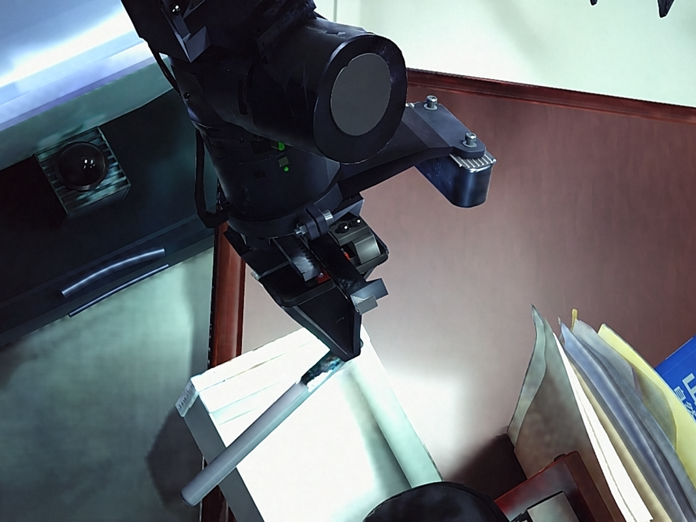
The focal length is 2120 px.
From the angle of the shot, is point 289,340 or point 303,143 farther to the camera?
point 289,340

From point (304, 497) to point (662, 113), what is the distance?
425mm

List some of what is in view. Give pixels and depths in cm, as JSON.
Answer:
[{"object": "grey pen", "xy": [278, 416], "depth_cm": 109.8}]

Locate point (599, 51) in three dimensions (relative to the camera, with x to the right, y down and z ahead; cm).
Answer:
(28.8, -24.0, 242.4)

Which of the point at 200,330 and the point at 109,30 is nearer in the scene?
the point at 109,30

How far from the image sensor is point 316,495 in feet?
4.203

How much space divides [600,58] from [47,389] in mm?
750

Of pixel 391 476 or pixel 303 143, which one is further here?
pixel 391 476

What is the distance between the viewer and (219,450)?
4.065ft

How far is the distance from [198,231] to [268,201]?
111.0 cm

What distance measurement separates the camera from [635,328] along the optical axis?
57.10 inches

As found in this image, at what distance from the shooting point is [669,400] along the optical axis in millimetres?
1161

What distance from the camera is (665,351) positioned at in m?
1.450

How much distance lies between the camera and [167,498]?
2127mm

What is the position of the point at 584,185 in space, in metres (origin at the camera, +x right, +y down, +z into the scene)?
(0.165, -0.053, 1.479)

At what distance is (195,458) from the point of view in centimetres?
214.8

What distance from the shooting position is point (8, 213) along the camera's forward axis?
6.709ft

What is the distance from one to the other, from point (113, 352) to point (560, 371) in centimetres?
109.5
